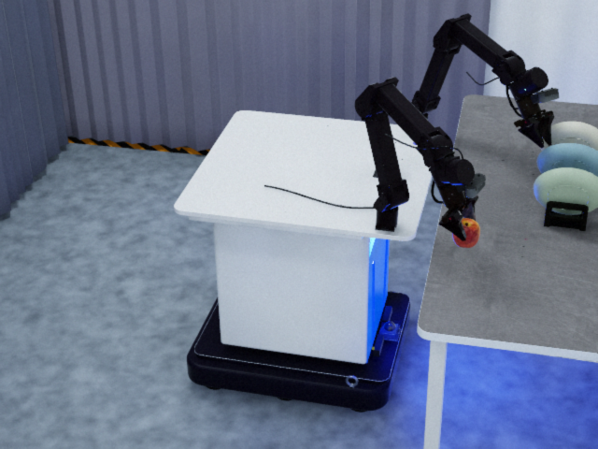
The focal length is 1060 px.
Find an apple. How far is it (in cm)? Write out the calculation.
Location: (473, 227)
Edges: (458, 246), (476, 221)
Size in pixels = √((476 - 458)² + (246 - 221)²) = 31 px
Real size ≈ 7.9 cm
Depth = focal length × real size / size in pixels = 1060 × 7.9 / 31 = 270.1 cm
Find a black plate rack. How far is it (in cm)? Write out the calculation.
Location: (557, 217)
Edges: (544, 213), (586, 218)
Size in pixels = √((586 - 544)² + (218 - 213)²) = 42 px
Real size ≈ 11.4 cm
Depth = focal length × real size / size in pixels = 1060 × 11.4 / 42 = 287.7 cm
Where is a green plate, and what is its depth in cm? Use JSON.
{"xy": [556, 181], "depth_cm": 290.9}
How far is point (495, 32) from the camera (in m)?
4.402
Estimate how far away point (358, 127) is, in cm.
354.8
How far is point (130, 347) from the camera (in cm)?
378.7
